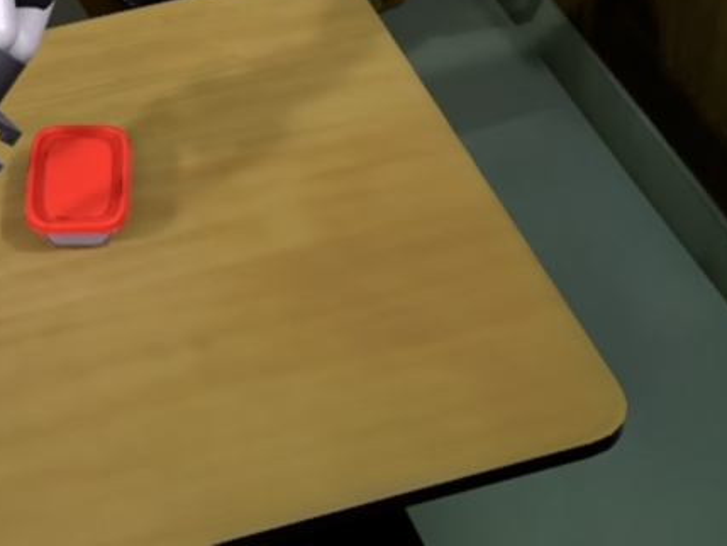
the red lid near <78, 182> width (real):
0.09 m
